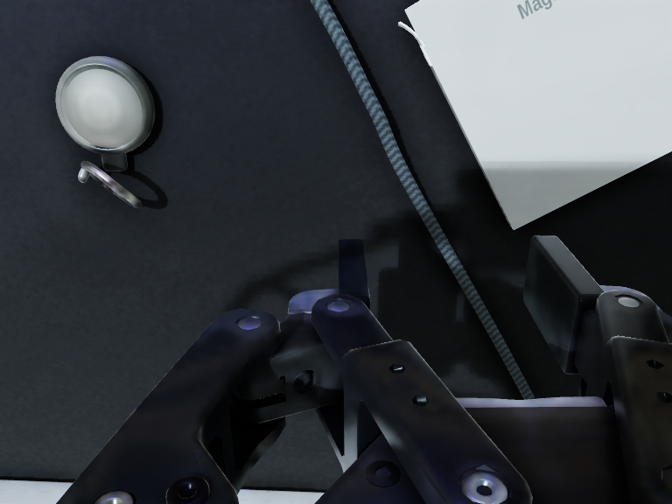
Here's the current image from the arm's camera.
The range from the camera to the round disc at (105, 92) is two hundred one millimetres.
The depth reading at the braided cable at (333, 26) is one hundred ninety millimetres.
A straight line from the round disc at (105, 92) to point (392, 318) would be one hundred thirty-nine millimetres long.
